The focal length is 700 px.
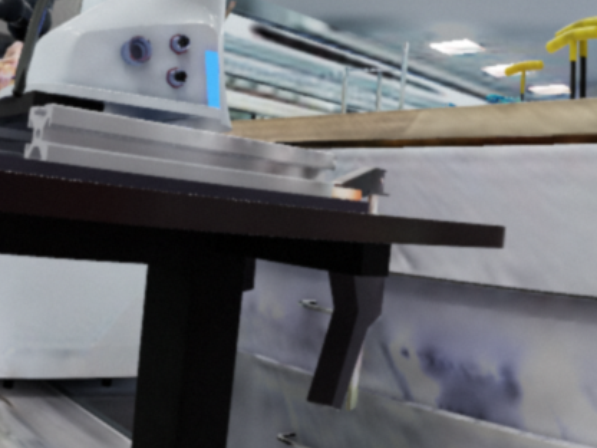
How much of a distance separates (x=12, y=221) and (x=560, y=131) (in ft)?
1.704

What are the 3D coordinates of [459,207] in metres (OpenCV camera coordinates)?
(0.171, -0.015, 0.726)

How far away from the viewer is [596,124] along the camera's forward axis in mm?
638

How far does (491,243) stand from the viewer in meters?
0.533

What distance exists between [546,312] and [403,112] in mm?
294

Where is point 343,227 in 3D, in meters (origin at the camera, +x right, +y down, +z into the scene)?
(0.027, 0.002, 0.421)

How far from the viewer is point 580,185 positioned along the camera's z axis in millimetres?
626

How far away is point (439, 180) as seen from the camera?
747mm

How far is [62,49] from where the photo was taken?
53.1cm

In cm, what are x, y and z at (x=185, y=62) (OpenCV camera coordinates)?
(-9.7, -13.9, 58.4)

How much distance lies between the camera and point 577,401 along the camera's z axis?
63.7 cm

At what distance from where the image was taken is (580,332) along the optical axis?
642 mm

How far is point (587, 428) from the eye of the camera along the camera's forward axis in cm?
62.6

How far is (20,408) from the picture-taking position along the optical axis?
207.1 centimetres
